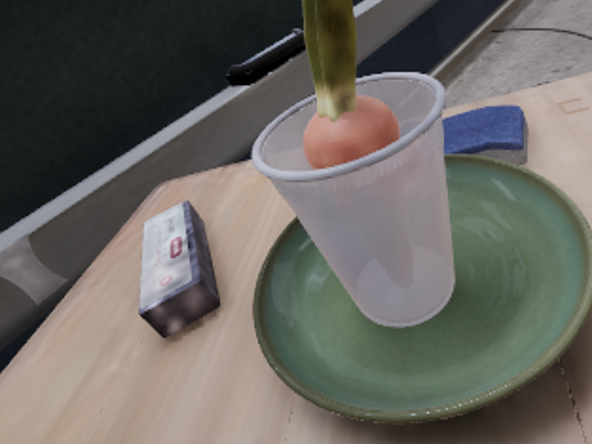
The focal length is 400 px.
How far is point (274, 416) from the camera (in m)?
0.23
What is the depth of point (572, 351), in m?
0.20
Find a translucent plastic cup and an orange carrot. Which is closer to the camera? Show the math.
Translucent plastic cup: pixel (391, 260), depth ~ 19.3 cm
Orange carrot: pixel (351, 118), depth ~ 15.7 cm
Comparison: 15.7 < 19.3
Closer: orange carrot
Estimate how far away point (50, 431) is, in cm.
27.9
